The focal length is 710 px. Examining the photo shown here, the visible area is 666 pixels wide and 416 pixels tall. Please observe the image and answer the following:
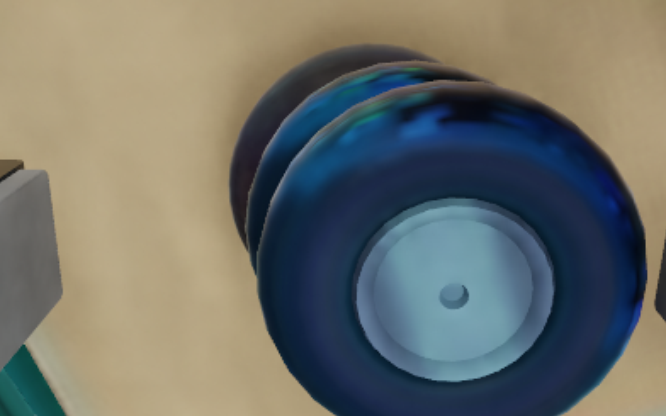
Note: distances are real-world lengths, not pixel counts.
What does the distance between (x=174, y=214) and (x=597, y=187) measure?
2.89 inches

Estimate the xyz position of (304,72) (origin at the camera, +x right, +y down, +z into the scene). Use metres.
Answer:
(-0.004, -0.019, 0.100)

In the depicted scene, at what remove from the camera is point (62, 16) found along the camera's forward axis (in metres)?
0.11

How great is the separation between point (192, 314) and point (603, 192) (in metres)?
0.08

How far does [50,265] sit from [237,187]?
0.095ft

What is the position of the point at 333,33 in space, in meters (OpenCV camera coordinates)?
(0.000, -0.027, 0.110)

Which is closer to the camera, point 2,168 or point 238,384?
point 2,168

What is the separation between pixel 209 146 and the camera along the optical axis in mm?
117

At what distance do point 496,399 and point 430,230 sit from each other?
2.2cm

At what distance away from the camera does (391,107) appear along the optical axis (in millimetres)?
73

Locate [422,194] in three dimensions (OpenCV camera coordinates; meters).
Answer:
(0.009, -0.001, 0.073)

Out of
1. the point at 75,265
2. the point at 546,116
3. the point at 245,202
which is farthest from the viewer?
the point at 75,265

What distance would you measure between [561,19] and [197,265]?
73mm

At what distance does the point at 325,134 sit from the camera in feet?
0.25

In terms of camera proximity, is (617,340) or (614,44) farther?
(614,44)

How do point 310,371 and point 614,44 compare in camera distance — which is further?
point 614,44

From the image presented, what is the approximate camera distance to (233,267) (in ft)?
0.41

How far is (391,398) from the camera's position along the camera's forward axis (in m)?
0.08

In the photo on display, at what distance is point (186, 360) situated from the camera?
131 millimetres

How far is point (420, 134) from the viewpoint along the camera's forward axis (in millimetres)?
71

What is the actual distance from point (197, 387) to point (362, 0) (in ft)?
0.25

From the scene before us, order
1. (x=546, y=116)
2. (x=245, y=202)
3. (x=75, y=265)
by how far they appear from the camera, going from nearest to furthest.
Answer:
(x=546, y=116) → (x=245, y=202) → (x=75, y=265)

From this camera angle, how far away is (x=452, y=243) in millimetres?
76
